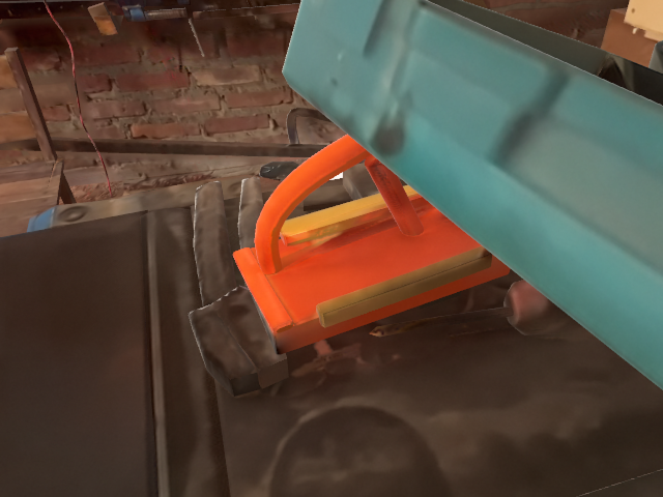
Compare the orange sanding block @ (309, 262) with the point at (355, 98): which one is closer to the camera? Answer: point at (355, 98)
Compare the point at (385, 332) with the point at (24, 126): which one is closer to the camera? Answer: point at (385, 332)
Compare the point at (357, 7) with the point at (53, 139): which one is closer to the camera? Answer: point at (357, 7)
